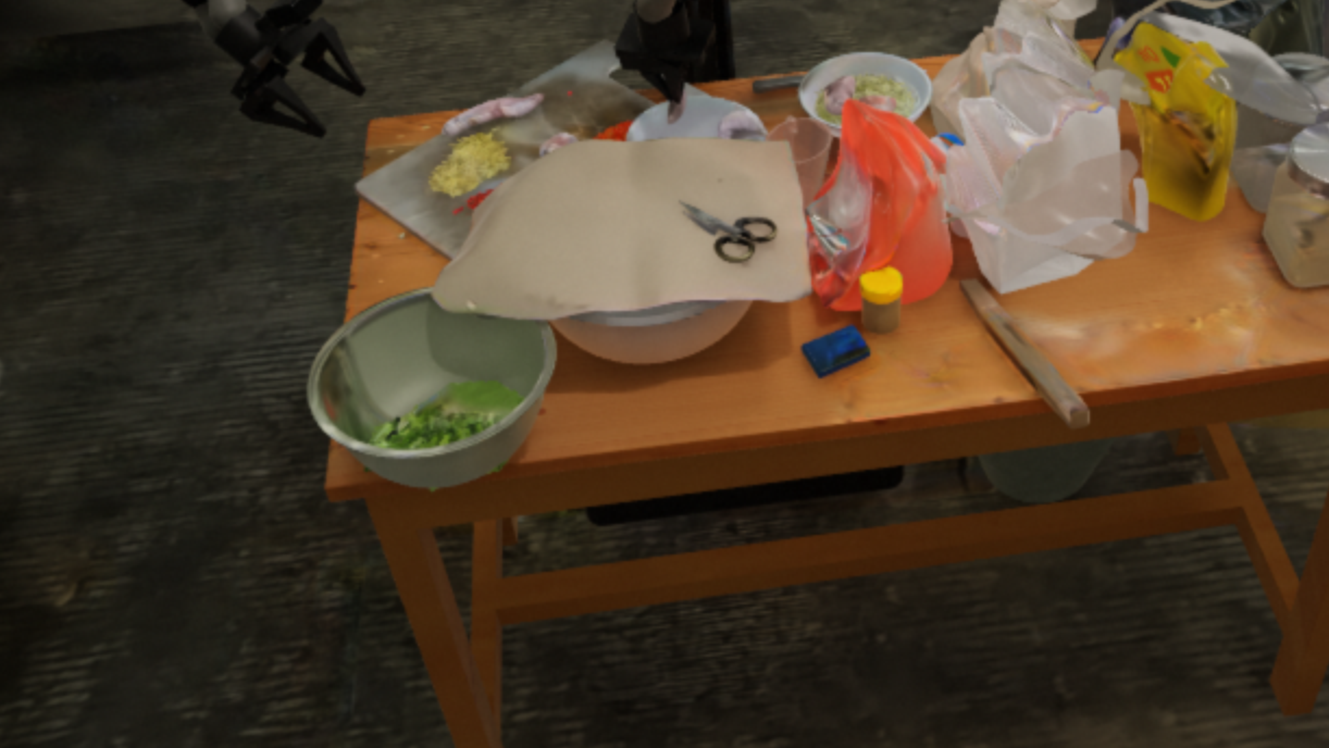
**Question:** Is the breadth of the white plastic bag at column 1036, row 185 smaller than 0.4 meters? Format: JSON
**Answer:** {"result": true}

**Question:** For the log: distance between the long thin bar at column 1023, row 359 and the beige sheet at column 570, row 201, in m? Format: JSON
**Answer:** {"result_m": 0.50}

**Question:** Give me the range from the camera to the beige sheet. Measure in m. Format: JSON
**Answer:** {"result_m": 1.60}

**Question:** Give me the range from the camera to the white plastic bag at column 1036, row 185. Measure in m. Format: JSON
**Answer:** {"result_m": 1.60}

